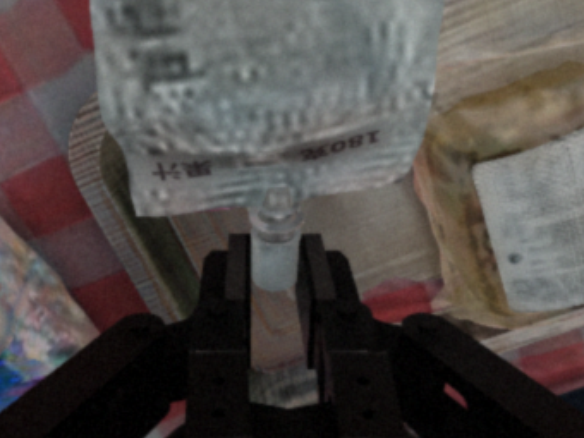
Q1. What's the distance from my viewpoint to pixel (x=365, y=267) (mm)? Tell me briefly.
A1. 321 mm from the camera.

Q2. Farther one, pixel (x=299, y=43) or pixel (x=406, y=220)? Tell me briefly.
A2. Pixel (x=406, y=220) is further.

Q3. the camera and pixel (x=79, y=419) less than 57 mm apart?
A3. Nope.

